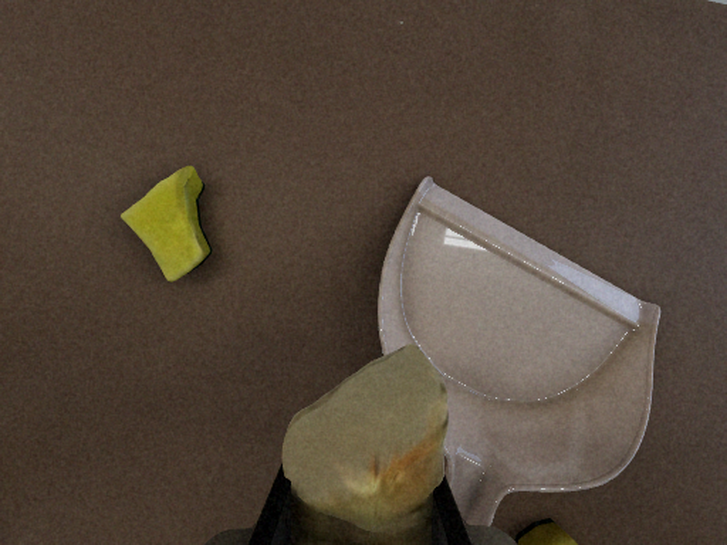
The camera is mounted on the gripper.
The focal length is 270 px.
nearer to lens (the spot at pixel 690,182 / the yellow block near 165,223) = The yellow block near 165,223
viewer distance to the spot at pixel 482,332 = 22.4 centimetres
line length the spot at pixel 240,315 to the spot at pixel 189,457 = 12.2 centimetres
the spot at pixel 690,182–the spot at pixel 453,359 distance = 26.3 centimetres
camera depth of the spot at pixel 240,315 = 21.8 centimetres
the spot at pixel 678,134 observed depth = 23.5 centimetres
